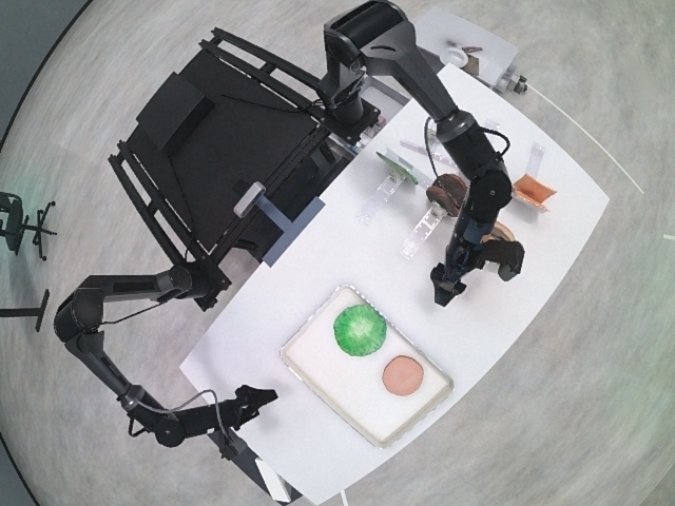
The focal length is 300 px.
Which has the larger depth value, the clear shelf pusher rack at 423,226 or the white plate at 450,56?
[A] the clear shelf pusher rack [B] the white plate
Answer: B
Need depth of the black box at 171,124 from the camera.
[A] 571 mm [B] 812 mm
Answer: B
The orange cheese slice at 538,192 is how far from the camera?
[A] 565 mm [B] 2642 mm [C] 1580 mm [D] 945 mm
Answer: A
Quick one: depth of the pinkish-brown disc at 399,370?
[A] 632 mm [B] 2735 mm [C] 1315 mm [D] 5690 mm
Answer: A
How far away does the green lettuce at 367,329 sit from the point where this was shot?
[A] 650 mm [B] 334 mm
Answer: A
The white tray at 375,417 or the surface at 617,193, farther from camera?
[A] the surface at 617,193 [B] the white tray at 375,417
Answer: A
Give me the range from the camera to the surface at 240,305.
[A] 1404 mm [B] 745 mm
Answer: B
